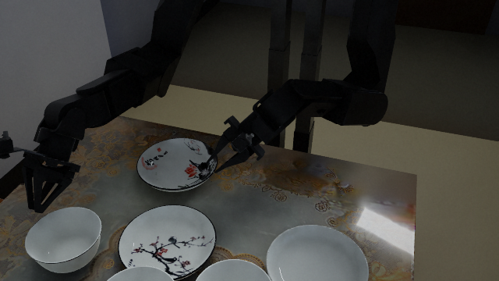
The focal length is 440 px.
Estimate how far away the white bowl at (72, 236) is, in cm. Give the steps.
Actual size ≈ 13.2 cm
Edge pixels: (40, 264), (93, 211)
Apparent size = √((93 - 40)² + (264 - 211)²) = 75 px
Distance from the camera = focal length · actual size / apparent size = 440 · 13.2 / 75 = 77.4 cm
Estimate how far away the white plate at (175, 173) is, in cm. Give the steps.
Actual size ≈ 18.3 cm
Edge pixels: (136, 165), (217, 165)
Apparent size = 217 - 136 = 81 px
Distance from the camera = focal length · actual size / apparent size = 440 · 18.3 / 81 = 99.4 cm
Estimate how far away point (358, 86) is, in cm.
103.7
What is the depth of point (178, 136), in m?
1.138
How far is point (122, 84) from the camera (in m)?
0.916
